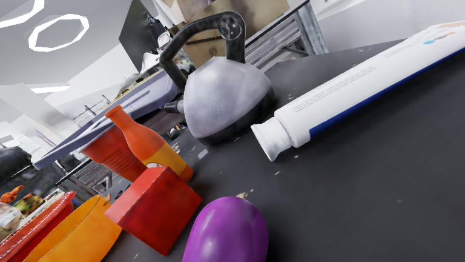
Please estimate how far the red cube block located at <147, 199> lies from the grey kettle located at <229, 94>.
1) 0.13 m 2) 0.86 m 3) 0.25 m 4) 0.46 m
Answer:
1) 0.13 m
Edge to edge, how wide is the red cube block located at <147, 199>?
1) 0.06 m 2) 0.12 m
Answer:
1) 0.06 m
